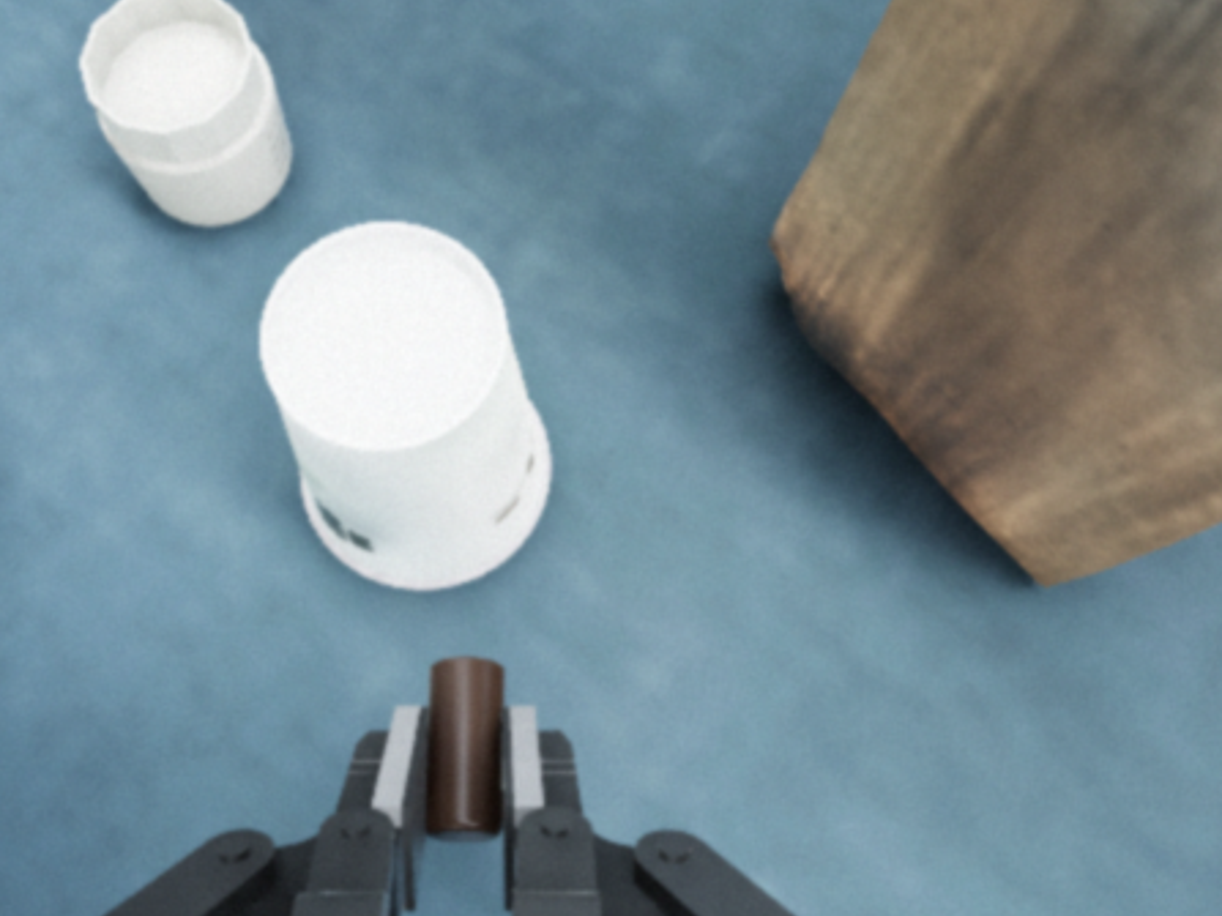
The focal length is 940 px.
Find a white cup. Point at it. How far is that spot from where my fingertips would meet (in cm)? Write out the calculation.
Where the fingertips would meet: at (465, 764), depth ≈ 19.0 cm
White cup: at (373, 321), depth ≈ 20.1 cm
Ahead = object depth - fingertip depth = 20.1 - 19.0 = 1.1 cm
Right of the fingertips ≈ -2.0 cm
Down from the fingertips ≈ -9.2 cm
Distance = √(ahead² + right² + down²) = √(1.1² + (-2.0)² + (-9.2)²) = 9.5 cm
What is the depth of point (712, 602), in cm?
26.9
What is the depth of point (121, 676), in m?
0.268
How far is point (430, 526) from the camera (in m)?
0.231
